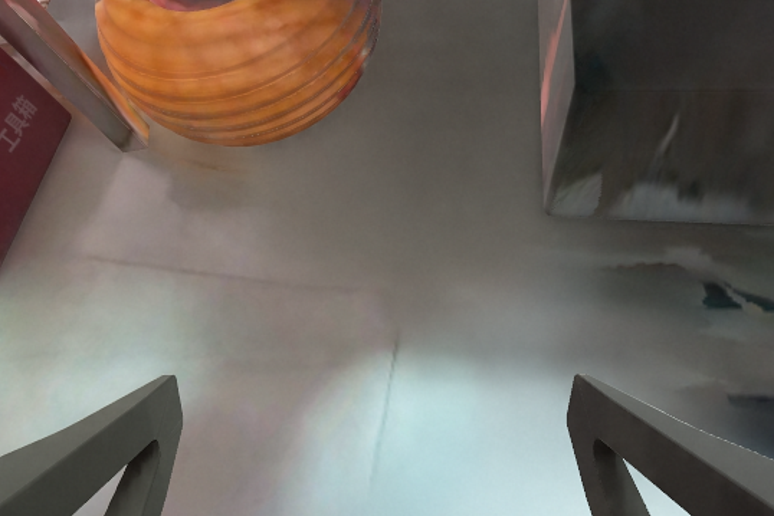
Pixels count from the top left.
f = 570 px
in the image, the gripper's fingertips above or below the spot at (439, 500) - above
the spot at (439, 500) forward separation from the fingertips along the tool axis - 26.4 centimetres
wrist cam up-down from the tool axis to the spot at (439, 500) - 33.7 centimetres down
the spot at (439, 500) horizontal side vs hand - right
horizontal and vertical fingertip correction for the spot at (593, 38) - 16.0 centimetres to the right, then 5.2 centimetres up
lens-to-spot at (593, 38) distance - 40.0 centimetres
